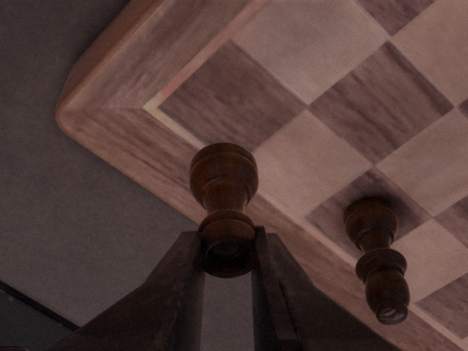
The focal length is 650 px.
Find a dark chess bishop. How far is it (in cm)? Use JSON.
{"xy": [386, 294], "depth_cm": 18.1}
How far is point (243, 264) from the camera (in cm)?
14.2
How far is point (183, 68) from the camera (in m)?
0.180
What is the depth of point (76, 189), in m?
0.241
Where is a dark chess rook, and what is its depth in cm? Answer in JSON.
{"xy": [228, 229], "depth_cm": 13.6}
